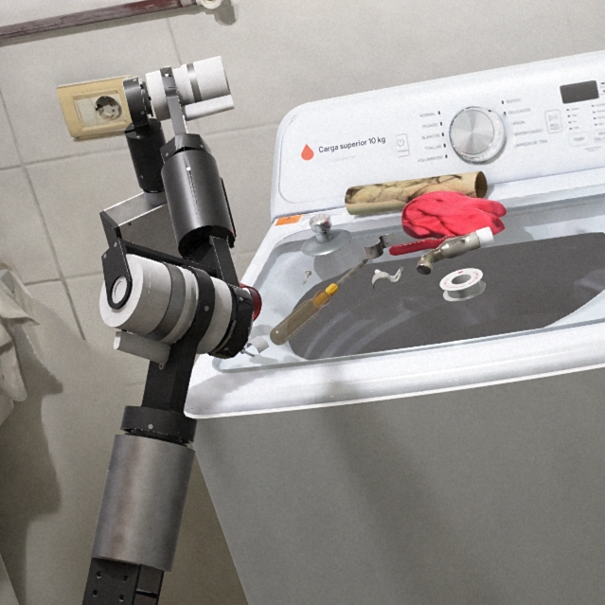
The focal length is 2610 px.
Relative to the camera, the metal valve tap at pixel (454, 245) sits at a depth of three hundred twenty-seven centimetres.
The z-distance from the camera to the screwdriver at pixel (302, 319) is three hundred twenty-two centimetres.
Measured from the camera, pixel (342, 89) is three hundred seventy-eight centimetres away.
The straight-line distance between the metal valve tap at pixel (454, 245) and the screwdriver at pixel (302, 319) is twenty-two centimetres.
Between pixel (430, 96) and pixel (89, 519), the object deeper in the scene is pixel (89, 519).
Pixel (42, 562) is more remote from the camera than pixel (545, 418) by one hundred thirty-three centimetres.
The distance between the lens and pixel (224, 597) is four hundred twenty-seven centimetres.
